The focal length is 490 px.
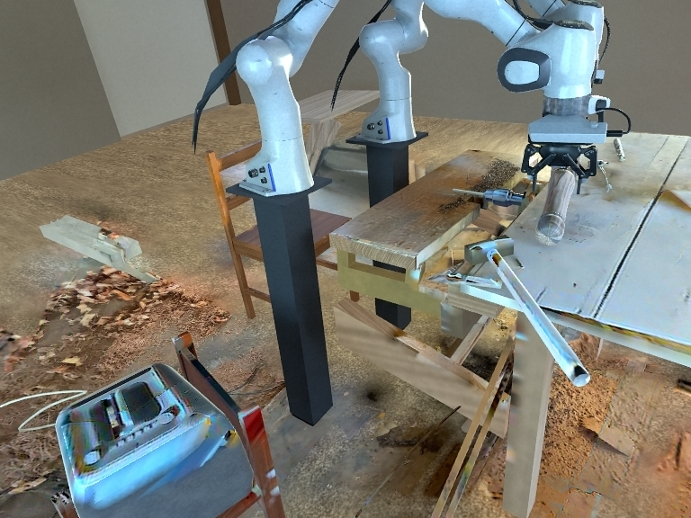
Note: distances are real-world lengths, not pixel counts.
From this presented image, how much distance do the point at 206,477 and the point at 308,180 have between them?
0.78 meters

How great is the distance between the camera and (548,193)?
3.864 feet

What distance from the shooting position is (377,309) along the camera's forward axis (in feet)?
7.03

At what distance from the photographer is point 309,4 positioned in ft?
3.61

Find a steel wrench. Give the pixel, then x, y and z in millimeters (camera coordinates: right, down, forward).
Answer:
(459,278), at (229, 39, 982)

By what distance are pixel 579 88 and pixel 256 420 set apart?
37.62 inches

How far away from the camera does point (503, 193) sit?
1417mm

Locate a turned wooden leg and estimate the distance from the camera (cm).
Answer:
[547, 231], 103.1 cm

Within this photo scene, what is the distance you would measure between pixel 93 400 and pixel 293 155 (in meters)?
0.76

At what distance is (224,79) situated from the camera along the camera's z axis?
120.1 centimetres

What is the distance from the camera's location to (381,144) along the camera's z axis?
1717 millimetres

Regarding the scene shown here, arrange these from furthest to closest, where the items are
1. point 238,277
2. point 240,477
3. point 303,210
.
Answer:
point 238,277 > point 303,210 > point 240,477

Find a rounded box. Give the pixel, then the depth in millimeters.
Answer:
(140, 436), 999 millimeters

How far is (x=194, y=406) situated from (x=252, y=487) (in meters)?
0.29

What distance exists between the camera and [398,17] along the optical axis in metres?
1.60

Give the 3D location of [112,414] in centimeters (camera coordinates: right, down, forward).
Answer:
(-50.6, 33.7, 106.1)

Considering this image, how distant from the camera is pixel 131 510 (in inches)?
37.91

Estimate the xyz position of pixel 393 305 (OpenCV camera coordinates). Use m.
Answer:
(0.204, 0.197, 2.071)

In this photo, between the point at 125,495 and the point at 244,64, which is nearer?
the point at 125,495

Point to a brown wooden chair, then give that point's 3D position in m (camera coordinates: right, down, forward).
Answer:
(249,243), at (-0.408, -0.067, 2.077)

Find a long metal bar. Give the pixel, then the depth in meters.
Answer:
(480, 254), 1.020 meters

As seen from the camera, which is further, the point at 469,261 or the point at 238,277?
the point at 238,277
